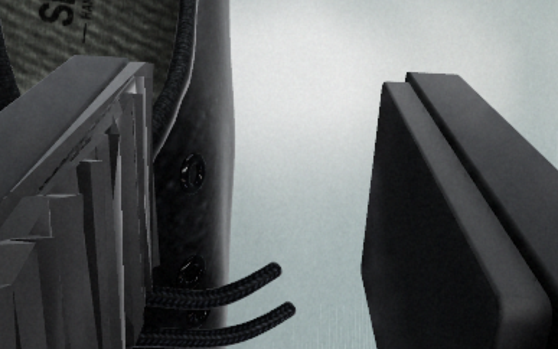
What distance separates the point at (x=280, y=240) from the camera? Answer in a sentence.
The point at (x=280, y=240) sits 9.5 in from the camera.
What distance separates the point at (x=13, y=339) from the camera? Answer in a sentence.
The point at (x=13, y=339) sits 1.5 in from the camera.
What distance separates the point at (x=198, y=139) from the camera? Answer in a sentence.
The point at (x=198, y=139) sits 4.8 in from the camera.
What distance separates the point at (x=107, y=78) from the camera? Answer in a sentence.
The point at (x=107, y=78) sits 2.7 in from the camera.
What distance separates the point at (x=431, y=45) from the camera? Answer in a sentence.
The point at (x=431, y=45) sits 10.6 in from the camera.
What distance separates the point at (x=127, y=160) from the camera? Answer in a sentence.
The point at (x=127, y=160) sits 2.6 in from the camera.
